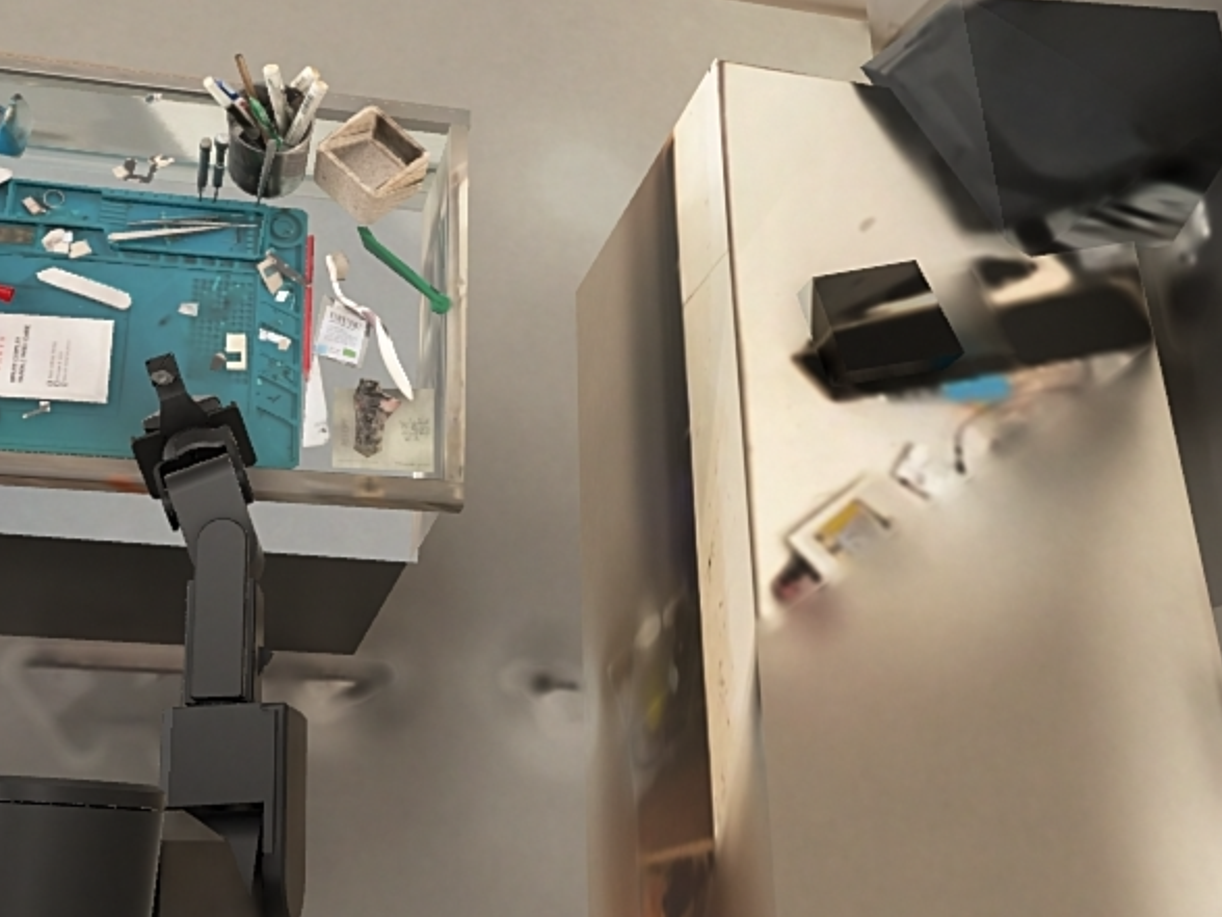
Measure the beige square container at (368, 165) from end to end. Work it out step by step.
Physical size ≈ 11.3 cm
Edge pixels: (332, 131), (406, 199)
Size in the image = √((406 - 332)² + (199 - 131)²) = 100 px
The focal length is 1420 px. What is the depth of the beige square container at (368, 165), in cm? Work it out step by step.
Distance from the camera = focal length × physical size / size in the image = 1420 × 11.3 / 100 = 160.5 cm
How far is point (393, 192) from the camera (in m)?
1.556
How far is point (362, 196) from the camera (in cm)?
153.4
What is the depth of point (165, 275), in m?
1.501
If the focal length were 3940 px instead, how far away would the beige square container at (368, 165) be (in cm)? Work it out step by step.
Distance from the camera = focal length × physical size / size in the image = 3940 × 11.3 / 100 = 445.2 cm
